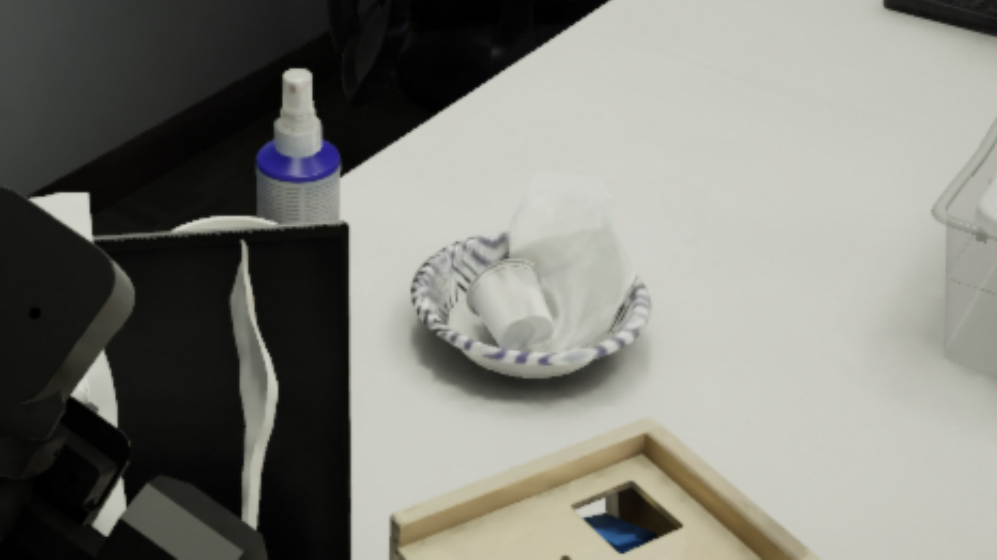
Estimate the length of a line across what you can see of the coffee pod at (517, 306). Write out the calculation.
True size: about 5.8 cm
Opposite edges: (485, 267), (544, 339)
Size in pixels = sqrt((544 - 485)^2 + (339 - 267)^2) = 93 px
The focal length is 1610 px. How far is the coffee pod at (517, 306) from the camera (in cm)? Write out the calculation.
Depth = focal length * true size / size in pixels = 1610 * 5.8 / 93 = 100.4 cm
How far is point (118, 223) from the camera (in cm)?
251.2
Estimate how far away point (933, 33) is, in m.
1.471
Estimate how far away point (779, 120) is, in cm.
131.3
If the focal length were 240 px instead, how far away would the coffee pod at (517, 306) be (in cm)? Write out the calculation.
Depth = focal length * true size / size in pixels = 240 * 5.8 / 93 = 15.0 cm
